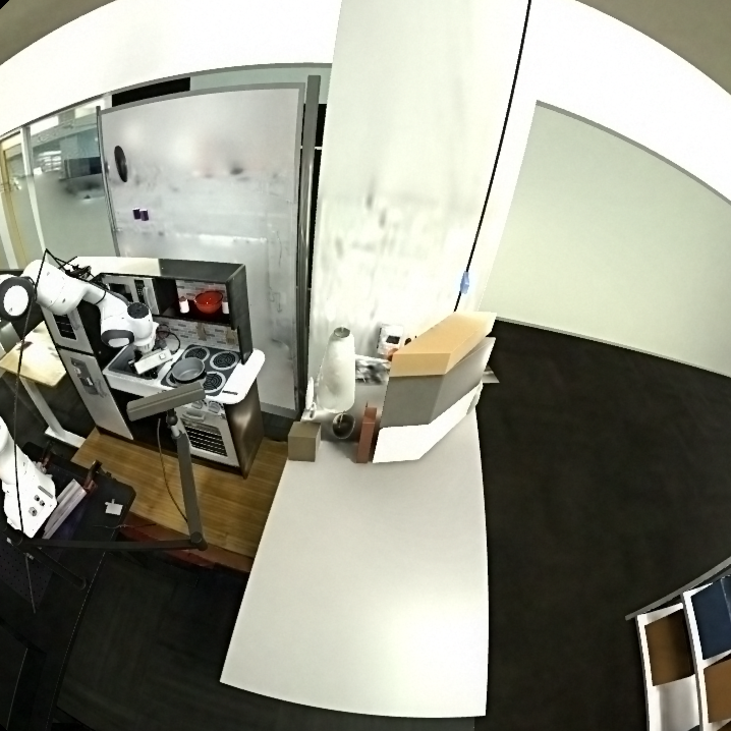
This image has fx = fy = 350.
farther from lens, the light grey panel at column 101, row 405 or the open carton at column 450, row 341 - The light grey panel.
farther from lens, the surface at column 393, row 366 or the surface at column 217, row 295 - The surface at column 217, row 295.
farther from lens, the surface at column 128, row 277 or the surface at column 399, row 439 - The surface at column 128, row 277.
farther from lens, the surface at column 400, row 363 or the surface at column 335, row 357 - The surface at column 335, row 357.
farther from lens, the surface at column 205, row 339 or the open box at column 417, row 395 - The surface at column 205, row 339.
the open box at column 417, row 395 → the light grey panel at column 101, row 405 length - 148cm.
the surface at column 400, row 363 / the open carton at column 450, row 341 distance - 11cm.
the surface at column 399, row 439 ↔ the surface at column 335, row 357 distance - 24cm.
